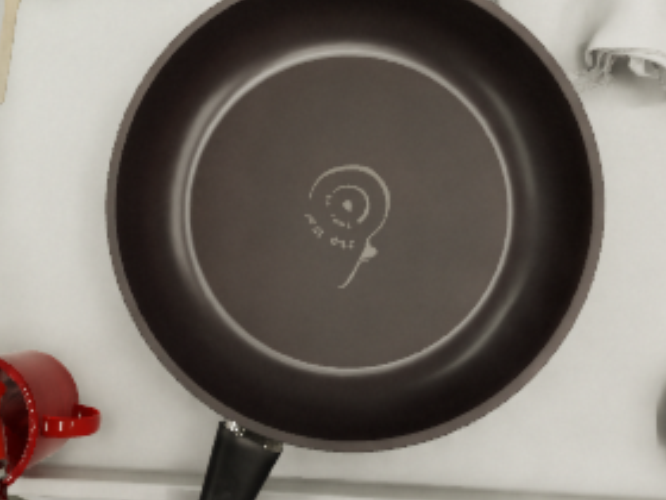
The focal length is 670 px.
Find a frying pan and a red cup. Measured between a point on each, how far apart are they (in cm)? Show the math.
Frying pan: at (362, 255), depth ≈ 47.0 cm
Red cup: at (51, 425), depth ≈ 43.0 cm
Offset across the image ≈ 23.2 cm
Depth offset = 47.0 - 43.0 = 4.0 cm
Total distance = sqrt(offset across the image^2 + depth offset^2) = sqrt(23.2^2 + 4.0^2) = 23.5 cm
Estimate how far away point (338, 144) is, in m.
0.480
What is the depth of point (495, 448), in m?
0.451
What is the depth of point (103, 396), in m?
0.491
